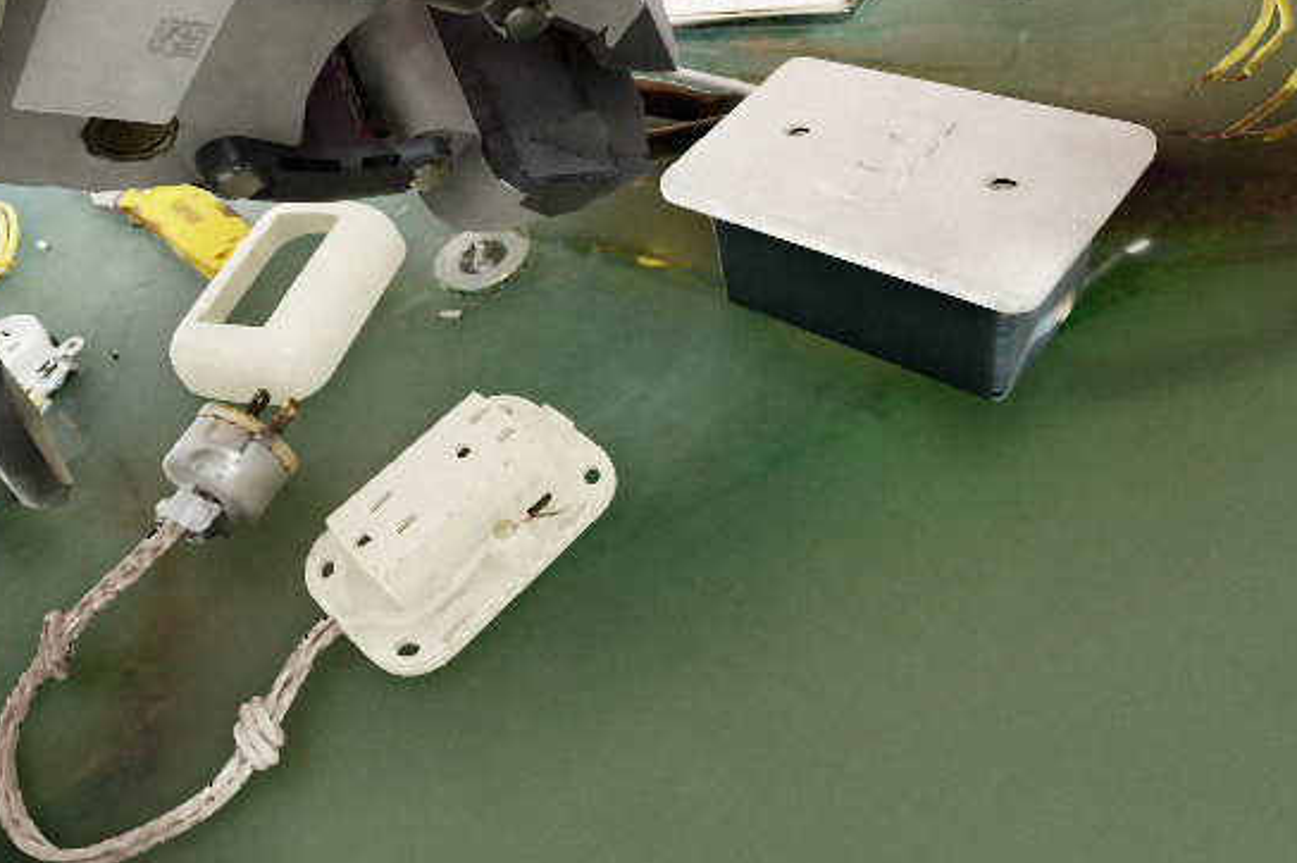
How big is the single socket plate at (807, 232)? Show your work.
Actual span ≈ 11.4 cm
Edge pixels: (712, 128), (1087, 271)
Span in pixels = √((1087 - 712)² + (271 - 128)²) = 401 px
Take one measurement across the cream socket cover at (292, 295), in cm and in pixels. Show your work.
Actual span ≈ 9.2 cm
Edge pixels: (219, 400), (359, 203)
Span in pixels = √((359 - 219)² + (400 - 203)²) = 242 px
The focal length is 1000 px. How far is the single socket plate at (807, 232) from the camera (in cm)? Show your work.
Depth = focal length × actual span / span in pixels = 1000 × 11.4 / 401 = 28.4 cm
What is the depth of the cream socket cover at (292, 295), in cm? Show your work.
Depth = focal length × actual span / span in pixels = 1000 × 9.2 / 242 = 38.0 cm
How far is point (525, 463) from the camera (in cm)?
28.5
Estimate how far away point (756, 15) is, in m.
0.43
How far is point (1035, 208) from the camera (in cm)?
25.0
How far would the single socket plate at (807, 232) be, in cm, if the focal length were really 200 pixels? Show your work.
Depth = focal length × actual span / span in pixels = 200 × 11.4 / 401 = 5.7 cm
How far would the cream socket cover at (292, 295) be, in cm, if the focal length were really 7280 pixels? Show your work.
Depth = focal length × actual span / span in pixels = 7280 × 9.2 / 242 = 276.8 cm
